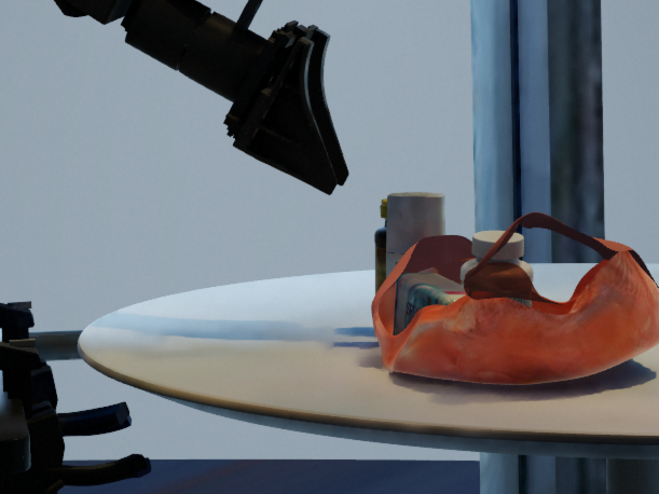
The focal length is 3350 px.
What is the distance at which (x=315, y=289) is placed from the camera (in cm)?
299.3

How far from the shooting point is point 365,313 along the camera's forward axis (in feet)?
9.337

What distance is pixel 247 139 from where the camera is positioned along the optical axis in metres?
2.611

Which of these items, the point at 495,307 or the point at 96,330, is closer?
the point at 495,307

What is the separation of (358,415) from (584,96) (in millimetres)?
1398

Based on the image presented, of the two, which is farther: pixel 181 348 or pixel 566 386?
pixel 181 348

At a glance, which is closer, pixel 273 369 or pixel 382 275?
pixel 273 369

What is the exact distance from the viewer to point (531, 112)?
12.434 feet

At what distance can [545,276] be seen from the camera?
308.3 cm

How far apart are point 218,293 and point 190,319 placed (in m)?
0.160

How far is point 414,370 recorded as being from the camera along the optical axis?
2.503 metres

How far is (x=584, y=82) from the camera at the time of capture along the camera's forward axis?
368.9cm

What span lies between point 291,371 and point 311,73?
27.9 centimetres

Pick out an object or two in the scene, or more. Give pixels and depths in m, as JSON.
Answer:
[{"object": "orange-red bag", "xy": [496, 326], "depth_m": 2.435}]

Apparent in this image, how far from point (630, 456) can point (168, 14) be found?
1.858 ft

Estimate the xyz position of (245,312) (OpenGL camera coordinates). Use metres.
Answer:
(-0.071, -0.055, -2.851)

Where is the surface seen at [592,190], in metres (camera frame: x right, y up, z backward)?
(0.290, 0.063, -3.706)

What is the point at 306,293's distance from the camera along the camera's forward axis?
2965 mm
